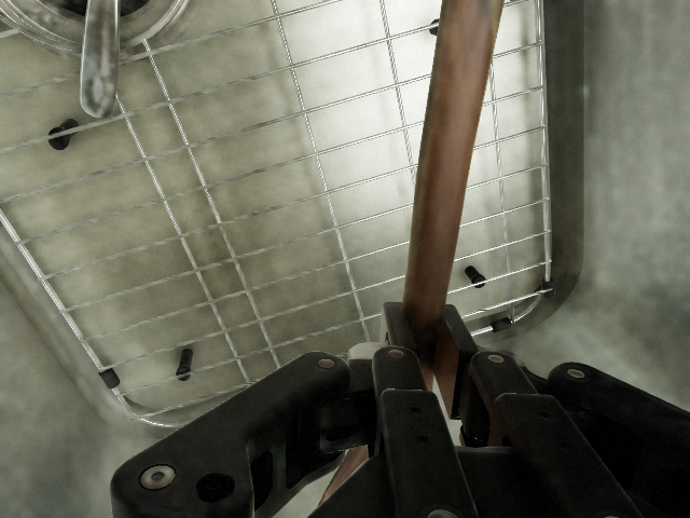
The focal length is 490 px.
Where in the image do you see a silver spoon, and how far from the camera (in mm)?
(106,24), 252 mm

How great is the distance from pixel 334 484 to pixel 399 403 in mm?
107

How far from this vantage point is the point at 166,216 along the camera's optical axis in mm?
344

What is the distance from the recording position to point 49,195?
1.057ft

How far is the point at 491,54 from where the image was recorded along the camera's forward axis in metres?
0.12

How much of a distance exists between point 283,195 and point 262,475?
265mm

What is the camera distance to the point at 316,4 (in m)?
0.27

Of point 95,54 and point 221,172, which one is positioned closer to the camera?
point 95,54

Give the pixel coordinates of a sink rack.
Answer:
(110, 379)

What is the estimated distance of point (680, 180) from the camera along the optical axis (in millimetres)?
270

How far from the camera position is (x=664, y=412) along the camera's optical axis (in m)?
0.11

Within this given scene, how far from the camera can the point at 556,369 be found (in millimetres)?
121

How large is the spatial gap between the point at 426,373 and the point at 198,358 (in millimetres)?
281

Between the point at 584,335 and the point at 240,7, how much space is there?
0.34m

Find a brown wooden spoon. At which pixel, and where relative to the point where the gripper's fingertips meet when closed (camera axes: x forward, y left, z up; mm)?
(459, 93), offset (-44, -5, 67)

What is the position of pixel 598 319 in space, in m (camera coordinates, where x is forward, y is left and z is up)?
(0.374, -0.194, -0.047)

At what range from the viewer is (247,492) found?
7.9 cm

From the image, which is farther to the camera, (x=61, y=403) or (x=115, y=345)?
(x=115, y=345)

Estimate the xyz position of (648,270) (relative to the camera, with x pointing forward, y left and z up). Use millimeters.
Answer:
(320, -198, -7)

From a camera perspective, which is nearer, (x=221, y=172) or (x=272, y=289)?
(x=221, y=172)
